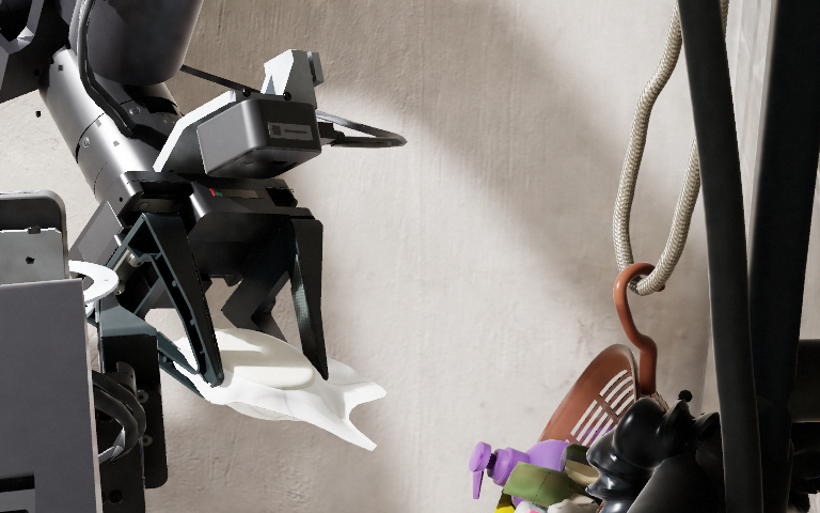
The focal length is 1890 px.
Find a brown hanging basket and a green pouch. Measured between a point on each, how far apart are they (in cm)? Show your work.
Brown hanging basket: at (648, 350), depth ≈ 120.9 cm
Green pouch: at (523, 484), depth ≈ 127.0 cm
Gap across the image ≈ 12.0 cm
Depth gap = 127.0 - 120.9 = 6.1 cm
Distance = sqrt(gap across the image^2 + depth gap^2) = sqrt(12.0^2 + 6.1^2) = 13.5 cm
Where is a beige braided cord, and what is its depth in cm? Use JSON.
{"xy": [650, 92], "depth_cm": 118.1}
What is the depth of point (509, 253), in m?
1.37
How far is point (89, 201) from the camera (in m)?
1.36
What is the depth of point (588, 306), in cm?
139.1
